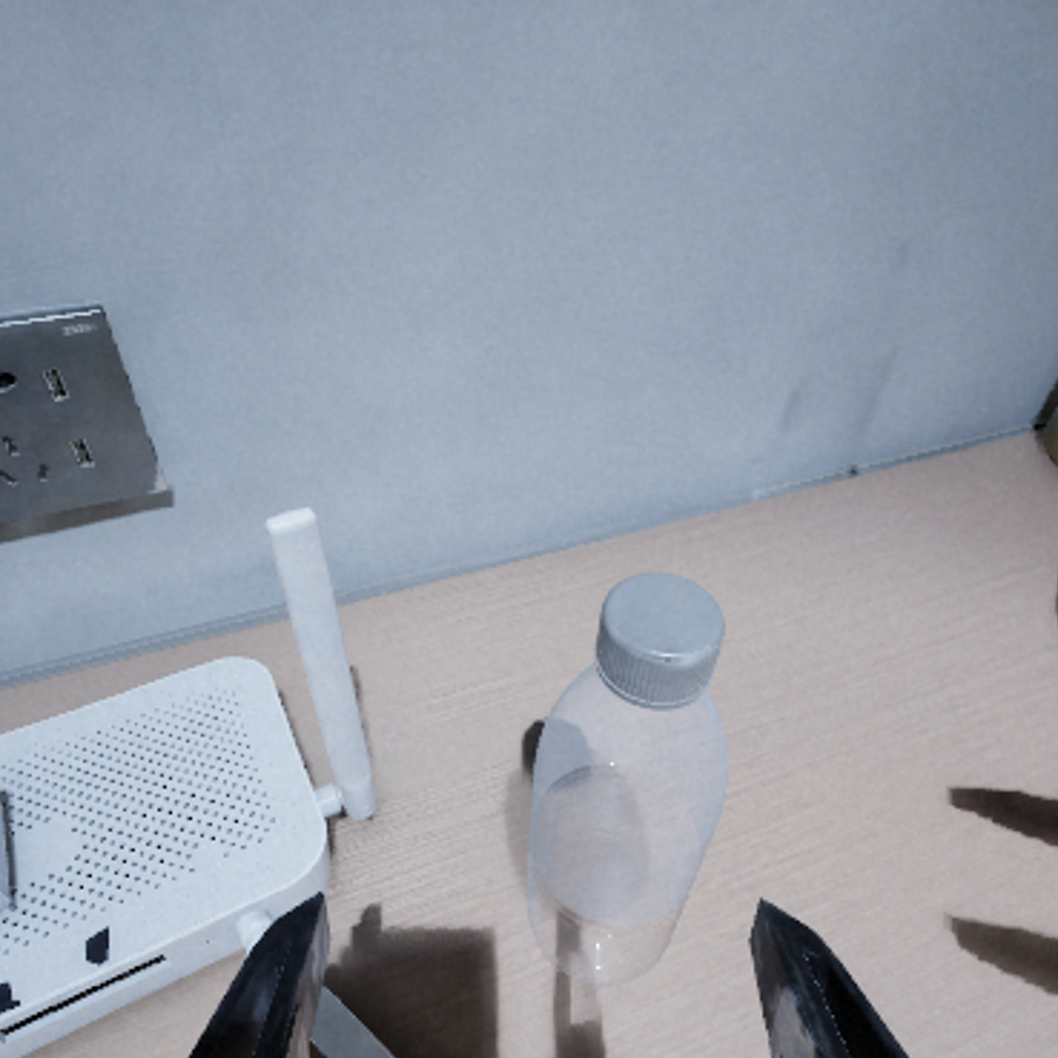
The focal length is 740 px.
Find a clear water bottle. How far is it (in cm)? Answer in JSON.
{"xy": [609, 832], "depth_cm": 20.1}
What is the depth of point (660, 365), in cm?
40.7
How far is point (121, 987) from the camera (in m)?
0.267
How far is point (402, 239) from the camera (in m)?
0.315
